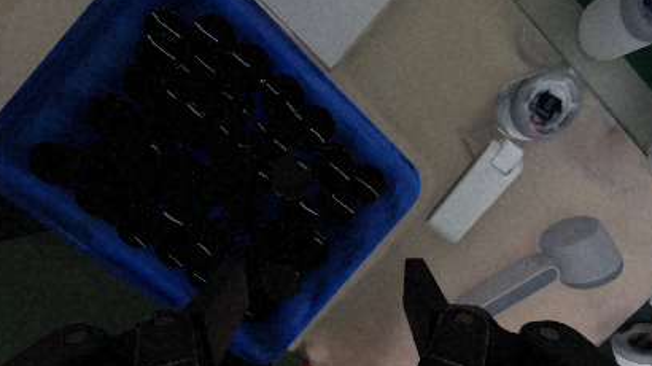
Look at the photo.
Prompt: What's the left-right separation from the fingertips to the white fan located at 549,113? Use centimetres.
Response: right 18.5

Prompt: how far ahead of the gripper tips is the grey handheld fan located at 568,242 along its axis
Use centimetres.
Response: 16.1

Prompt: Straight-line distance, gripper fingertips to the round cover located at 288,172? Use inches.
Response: 6.7

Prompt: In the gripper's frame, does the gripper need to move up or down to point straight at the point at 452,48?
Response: up

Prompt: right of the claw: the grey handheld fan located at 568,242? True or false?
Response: True

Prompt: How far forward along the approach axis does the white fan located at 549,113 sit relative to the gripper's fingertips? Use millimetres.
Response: 177

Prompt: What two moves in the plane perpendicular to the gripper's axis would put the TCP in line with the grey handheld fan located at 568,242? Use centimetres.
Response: right 22.0, down 5.4

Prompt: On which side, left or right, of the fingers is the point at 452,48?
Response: right

